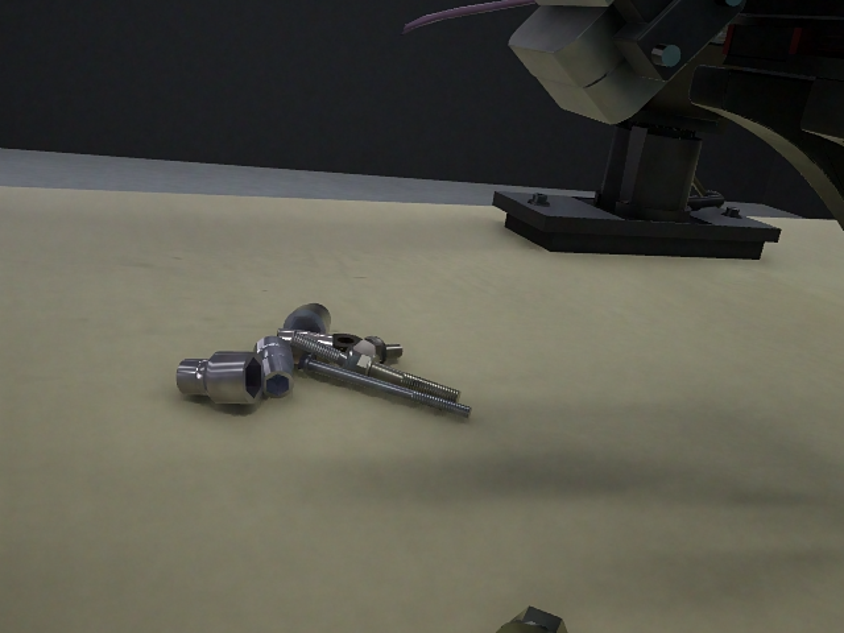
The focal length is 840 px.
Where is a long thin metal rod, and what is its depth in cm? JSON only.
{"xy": [307, 360], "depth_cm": 30.6}
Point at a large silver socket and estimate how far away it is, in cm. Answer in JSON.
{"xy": [240, 368], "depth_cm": 26.7}
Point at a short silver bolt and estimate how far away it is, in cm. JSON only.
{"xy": [344, 363], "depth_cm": 30.9}
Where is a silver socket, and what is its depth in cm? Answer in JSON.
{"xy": [265, 347], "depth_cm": 29.6}
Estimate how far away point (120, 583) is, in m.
0.19
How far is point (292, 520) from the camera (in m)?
0.22
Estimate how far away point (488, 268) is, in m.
0.50
